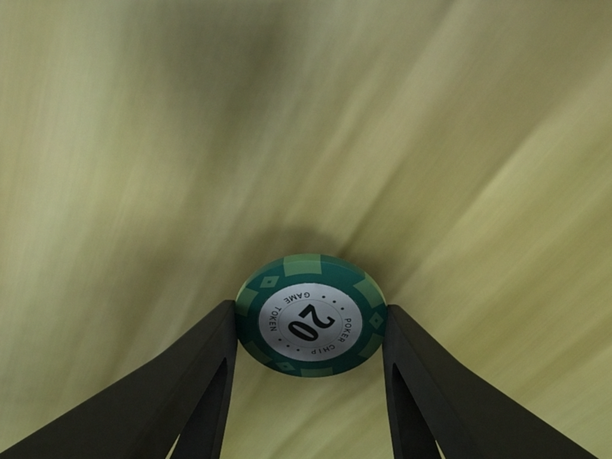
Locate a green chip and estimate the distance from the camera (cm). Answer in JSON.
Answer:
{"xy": [321, 320], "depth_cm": 11.0}

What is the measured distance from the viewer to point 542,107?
0.364 ft

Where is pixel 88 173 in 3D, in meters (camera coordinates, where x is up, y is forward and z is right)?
(0.016, 0.124, -0.063)

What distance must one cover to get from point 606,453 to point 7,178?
0.254 m

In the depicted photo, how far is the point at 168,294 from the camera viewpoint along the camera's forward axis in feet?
0.480

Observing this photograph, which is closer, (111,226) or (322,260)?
(322,260)

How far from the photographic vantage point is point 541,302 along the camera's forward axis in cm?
14.4

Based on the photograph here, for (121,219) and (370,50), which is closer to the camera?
(370,50)

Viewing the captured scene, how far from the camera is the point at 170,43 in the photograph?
0.345 feet

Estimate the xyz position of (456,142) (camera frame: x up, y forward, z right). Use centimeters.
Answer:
(2.4, 11.6, 4.1)

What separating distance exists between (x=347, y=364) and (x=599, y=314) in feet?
0.308

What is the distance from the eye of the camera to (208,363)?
8.5cm

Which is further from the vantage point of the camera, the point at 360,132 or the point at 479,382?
the point at 360,132

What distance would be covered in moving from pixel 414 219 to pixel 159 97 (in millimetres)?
80

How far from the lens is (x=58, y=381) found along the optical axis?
17.0 centimetres

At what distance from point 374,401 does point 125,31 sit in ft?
0.504

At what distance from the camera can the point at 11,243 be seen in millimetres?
137

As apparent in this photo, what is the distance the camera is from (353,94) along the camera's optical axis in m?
0.111
